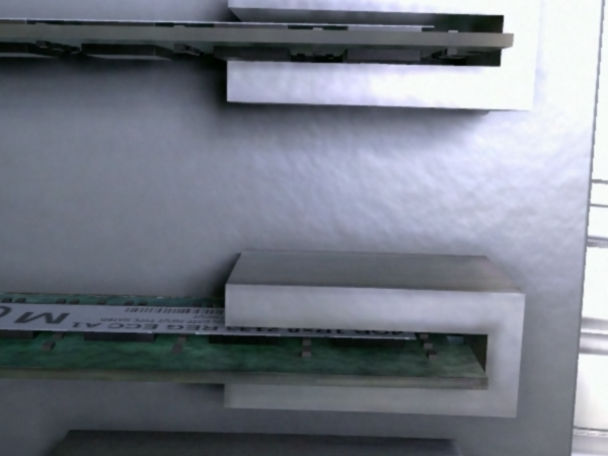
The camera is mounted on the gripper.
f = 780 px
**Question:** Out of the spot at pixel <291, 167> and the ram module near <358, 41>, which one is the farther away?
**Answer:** the spot at pixel <291, 167>

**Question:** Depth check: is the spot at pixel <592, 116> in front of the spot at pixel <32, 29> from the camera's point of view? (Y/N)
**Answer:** N

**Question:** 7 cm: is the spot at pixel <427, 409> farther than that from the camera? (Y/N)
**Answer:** Y

